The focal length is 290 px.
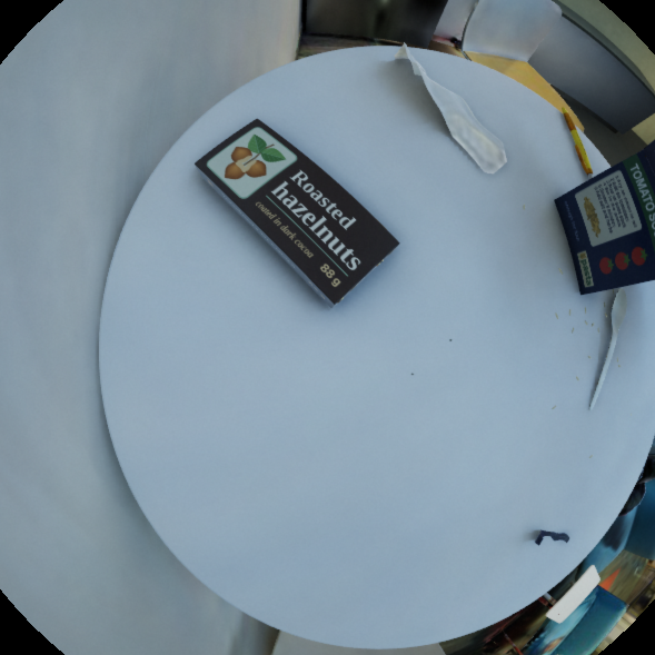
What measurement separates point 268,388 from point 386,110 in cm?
26.7

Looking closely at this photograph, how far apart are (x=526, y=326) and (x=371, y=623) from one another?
334 mm

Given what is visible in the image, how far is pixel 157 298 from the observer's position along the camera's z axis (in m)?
0.19

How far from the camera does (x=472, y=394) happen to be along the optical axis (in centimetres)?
20.7

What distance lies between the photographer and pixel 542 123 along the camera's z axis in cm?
24.0

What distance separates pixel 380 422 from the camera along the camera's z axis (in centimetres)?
20.0

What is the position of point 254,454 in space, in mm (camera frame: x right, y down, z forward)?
(-53, 91, 192)

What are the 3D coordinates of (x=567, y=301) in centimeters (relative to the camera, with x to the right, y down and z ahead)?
(24.1, -2.6, 22.2)

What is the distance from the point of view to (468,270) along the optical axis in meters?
0.21

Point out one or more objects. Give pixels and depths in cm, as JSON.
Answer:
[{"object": "dark blue open carton", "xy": [599, 225], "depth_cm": 17.8}, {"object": "white spoon", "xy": [618, 316], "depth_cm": 22.2}, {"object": "pen", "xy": [574, 132], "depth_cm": 23.6}, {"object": "dark printed bar package", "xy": [331, 267], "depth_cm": 18.4}]

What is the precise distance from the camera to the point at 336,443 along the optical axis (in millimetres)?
197

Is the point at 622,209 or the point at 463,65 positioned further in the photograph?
the point at 463,65

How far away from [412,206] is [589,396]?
27.7 cm

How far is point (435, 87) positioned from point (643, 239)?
23.8 cm

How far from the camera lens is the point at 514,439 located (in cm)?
20.8

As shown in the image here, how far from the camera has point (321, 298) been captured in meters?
0.20

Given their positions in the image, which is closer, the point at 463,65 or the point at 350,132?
the point at 350,132

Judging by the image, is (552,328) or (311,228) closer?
(311,228)
